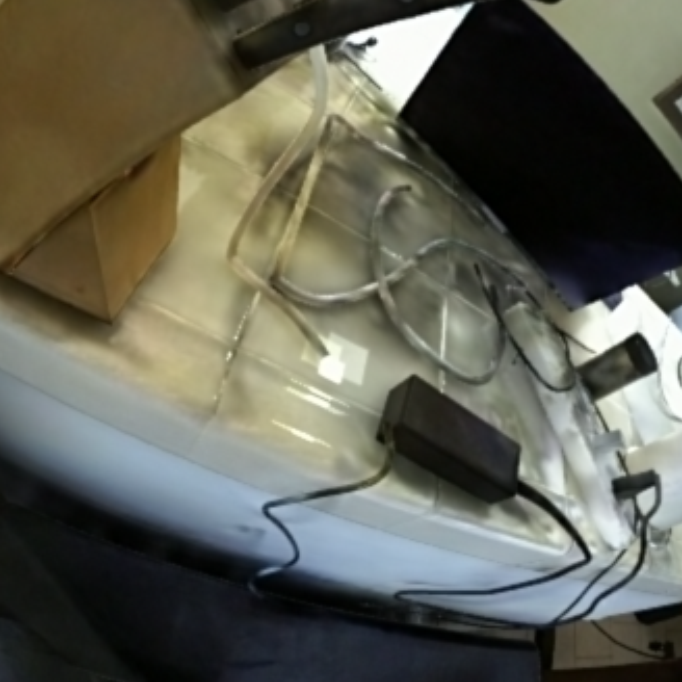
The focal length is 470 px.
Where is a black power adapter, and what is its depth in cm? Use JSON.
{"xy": [452, 450], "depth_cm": 29.3}
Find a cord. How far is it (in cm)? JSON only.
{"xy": [383, 148], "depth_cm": 46.4}
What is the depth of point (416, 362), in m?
0.354
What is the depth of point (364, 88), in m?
0.527
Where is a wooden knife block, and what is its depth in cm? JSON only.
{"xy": [136, 17], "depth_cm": 9.4}
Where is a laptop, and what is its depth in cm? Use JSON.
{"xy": [535, 171], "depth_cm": 45.2}
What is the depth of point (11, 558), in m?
0.345
